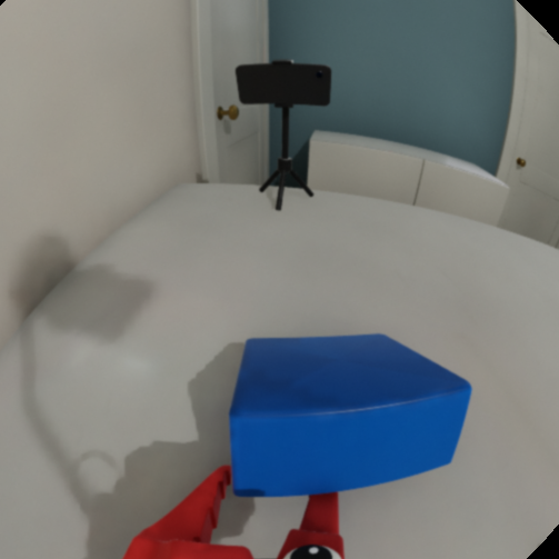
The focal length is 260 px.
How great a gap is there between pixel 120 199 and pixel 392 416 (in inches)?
19.18

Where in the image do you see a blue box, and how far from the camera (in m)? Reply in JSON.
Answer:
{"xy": [305, 430], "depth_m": 0.084}

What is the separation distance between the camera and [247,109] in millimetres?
939

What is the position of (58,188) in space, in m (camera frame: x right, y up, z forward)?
(-0.298, 0.128, 0.253)

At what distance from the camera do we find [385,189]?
1051mm

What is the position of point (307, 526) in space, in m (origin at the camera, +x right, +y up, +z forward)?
(0.012, -0.090, 0.066)

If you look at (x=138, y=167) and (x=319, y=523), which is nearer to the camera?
(x=319, y=523)

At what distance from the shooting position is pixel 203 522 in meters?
0.066

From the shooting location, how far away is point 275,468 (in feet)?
0.275

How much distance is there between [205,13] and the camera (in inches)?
16.63

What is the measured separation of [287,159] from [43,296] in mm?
444

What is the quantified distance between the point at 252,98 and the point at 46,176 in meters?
0.329

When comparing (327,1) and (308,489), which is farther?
(327,1)

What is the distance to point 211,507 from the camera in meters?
0.076

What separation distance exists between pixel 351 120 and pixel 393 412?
155.4 cm

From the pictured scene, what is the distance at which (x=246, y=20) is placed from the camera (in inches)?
27.70

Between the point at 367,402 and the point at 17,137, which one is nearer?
the point at 367,402

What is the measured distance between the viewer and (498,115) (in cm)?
97.2
